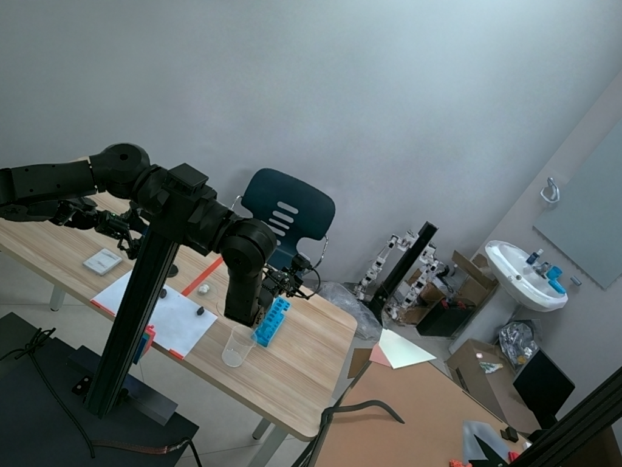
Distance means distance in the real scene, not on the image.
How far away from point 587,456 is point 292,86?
1911 mm

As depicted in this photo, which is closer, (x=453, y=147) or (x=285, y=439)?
(x=285, y=439)

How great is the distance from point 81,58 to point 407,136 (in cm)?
162.8

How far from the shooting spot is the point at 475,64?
99.58 inches

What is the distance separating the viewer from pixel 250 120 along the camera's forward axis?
7.545 ft

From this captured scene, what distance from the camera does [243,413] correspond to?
2183 mm

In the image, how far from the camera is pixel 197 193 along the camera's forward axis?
0.991 m

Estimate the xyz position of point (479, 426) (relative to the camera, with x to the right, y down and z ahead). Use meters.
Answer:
(0.558, 0.638, 1.620)

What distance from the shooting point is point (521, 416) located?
8.833ft

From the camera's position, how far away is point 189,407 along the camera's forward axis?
6.837ft

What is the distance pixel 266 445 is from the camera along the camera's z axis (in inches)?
55.23

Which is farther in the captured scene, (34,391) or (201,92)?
(201,92)

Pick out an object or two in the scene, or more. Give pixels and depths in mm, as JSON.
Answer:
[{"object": "clear beaker", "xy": [237, 345], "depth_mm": 1322}, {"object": "white streak plate", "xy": [110, 261], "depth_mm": 1463}, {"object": "clear petri dish", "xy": [194, 289], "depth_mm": 1542}]

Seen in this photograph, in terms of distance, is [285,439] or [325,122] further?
[325,122]

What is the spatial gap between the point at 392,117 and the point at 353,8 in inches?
24.24

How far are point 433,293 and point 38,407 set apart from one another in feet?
8.070

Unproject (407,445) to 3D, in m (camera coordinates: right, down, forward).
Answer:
(0.278, 0.608, 1.407)

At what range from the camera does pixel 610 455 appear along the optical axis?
5.539 ft
